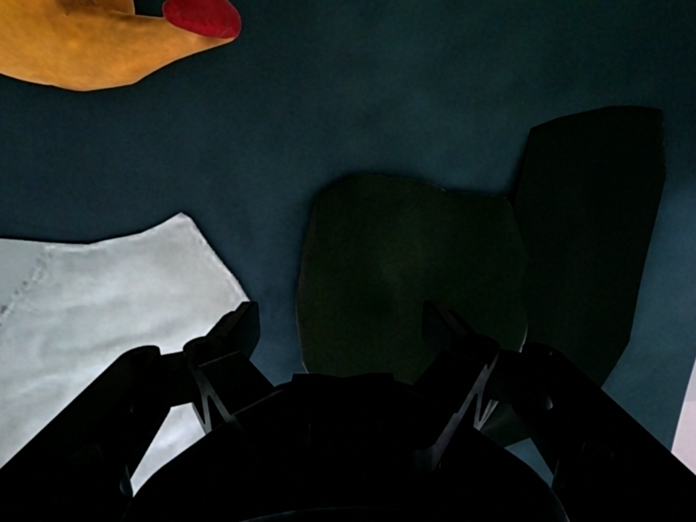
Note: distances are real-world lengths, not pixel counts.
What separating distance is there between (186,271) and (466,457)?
0.19m

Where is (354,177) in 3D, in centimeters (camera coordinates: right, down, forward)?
(0.3, -5.1, 17.3)

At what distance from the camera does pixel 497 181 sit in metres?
0.18

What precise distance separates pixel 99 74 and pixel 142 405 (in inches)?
5.77

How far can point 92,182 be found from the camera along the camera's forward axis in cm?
18.4

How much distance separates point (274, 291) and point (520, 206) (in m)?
0.17

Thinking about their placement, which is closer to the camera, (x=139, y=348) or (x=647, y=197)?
(x=139, y=348)

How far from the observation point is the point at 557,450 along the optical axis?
3.15 inches

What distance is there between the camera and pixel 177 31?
11.7 centimetres

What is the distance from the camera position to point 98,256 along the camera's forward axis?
0.19m

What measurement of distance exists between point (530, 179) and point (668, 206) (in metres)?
0.09

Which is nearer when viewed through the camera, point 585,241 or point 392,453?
point 392,453

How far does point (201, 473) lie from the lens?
56mm

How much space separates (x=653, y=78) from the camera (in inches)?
6.36

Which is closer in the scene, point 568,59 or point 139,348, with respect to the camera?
point 139,348

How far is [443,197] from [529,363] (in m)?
0.10

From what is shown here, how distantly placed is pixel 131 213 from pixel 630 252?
0.32 metres

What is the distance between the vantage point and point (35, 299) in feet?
0.66

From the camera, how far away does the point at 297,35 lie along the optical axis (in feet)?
0.53

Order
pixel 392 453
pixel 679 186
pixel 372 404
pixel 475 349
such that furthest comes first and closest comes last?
pixel 679 186 > pixel 475 349 > pixel 372 404 > pixel 392 453

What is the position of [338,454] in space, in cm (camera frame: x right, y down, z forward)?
(-0.2, 4.2, 6.1)

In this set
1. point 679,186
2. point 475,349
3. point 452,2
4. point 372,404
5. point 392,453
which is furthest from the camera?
point 679,186

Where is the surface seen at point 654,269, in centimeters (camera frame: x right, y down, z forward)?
(19.7, 0.6, 18.8)
